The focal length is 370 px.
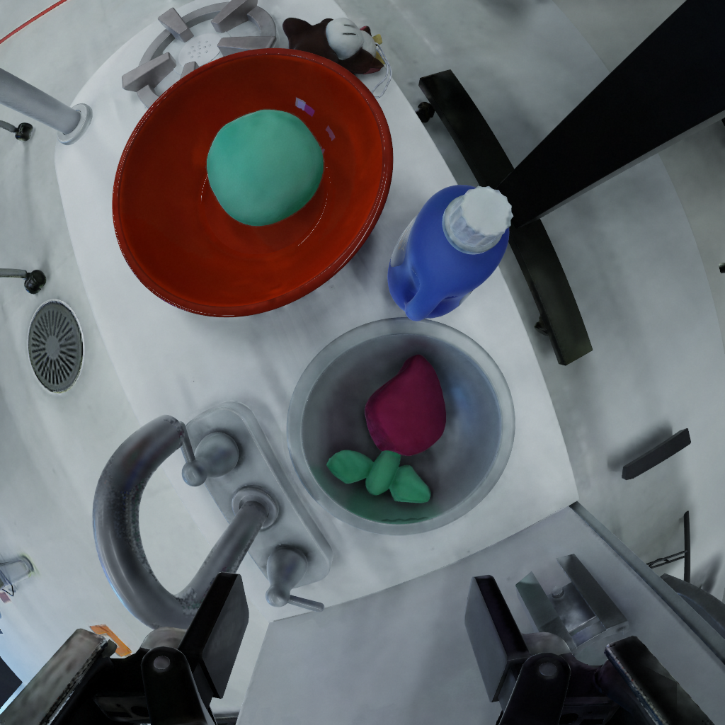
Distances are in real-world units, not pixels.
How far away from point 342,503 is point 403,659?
0.126m

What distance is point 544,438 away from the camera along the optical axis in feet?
0.845

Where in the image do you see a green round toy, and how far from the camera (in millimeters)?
(275, 145), 157 millimeters

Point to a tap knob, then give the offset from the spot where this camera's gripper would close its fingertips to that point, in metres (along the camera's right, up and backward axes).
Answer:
(210,453), offset (-0.093, 0.018, -0.106)

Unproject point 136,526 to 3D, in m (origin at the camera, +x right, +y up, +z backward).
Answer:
(-0.085, -0.062, -0.113)

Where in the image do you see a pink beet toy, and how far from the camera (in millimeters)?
(410, 432), 273 millimeters

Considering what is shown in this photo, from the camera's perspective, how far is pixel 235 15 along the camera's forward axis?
203 mm

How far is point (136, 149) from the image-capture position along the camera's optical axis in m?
0.167

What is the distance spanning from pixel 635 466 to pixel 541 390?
0.624 m

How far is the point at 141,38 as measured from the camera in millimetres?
221

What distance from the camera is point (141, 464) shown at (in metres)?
0.129

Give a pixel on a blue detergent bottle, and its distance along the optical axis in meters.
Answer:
(418,263), 0.154 meters

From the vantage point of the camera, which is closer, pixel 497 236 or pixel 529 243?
pixel 497 236

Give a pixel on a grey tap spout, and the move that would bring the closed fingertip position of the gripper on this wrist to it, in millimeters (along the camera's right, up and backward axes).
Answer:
(129, 588), offset (-83, -8, 10)

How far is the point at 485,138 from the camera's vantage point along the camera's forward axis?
561 mm

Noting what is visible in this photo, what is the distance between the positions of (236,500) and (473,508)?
0.177 metres

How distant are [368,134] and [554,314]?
539mm

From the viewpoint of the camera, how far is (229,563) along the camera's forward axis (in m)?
0.175

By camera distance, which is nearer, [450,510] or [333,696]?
[333,696]

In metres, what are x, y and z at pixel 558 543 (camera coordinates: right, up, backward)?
(0.147, -0.135, -0.230)

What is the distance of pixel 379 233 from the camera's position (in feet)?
0.798

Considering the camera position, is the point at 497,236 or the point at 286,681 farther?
the point at 286,681
